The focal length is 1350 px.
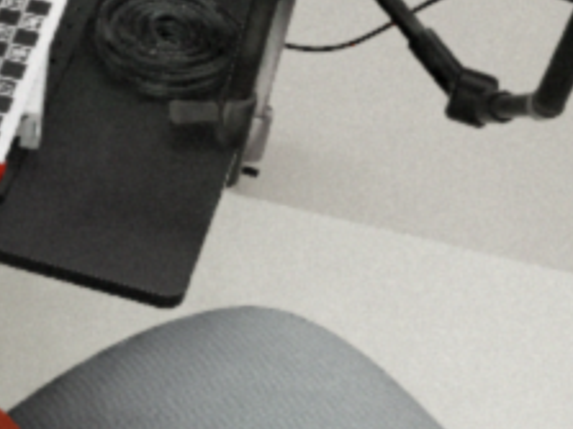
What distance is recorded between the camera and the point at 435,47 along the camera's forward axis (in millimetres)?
978

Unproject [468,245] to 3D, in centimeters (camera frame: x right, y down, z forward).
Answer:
(29.7, 5.0, 219.2)

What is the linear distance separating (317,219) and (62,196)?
43.86 inches

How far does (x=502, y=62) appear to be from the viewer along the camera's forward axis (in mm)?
2513

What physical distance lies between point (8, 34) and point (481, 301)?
1172 mm

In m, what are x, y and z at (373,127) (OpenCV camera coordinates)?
(0.151, -0.151, 2.339)

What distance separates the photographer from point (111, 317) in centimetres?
197.5

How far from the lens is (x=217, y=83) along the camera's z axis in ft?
3.901

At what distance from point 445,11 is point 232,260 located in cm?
78.1

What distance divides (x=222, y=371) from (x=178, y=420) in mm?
68

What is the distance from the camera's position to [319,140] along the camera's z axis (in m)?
2.295

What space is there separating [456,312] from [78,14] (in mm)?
1040

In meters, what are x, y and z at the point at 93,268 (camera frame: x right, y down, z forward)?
(-0.149, 0.042, 1.038)

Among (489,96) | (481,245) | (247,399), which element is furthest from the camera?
(481,245)

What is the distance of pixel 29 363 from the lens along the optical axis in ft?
6.223

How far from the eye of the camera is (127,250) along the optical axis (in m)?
1.057

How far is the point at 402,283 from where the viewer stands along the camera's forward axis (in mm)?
2113

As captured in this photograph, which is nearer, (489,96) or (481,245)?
(489,96)

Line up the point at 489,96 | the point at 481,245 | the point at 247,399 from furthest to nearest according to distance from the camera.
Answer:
the point at 481,245 > the point at 247,399 > the point at 489,96

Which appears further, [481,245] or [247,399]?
[481,245]

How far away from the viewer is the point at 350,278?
82.75 inches

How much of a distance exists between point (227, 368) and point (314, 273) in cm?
83.8
